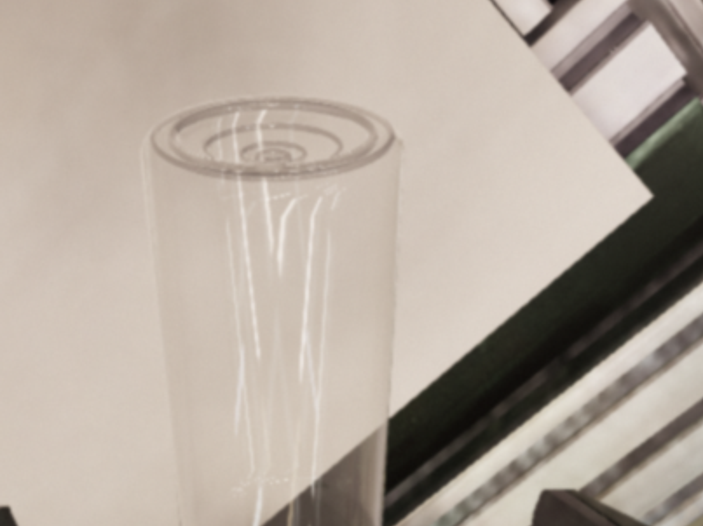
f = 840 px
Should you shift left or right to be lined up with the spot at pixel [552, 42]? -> Right.
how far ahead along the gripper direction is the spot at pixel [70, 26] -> 11.1cm.
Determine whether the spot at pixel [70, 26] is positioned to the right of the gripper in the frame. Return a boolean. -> False
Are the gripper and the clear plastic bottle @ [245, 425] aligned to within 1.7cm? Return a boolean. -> False
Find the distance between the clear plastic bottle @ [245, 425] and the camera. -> 19.2cm.
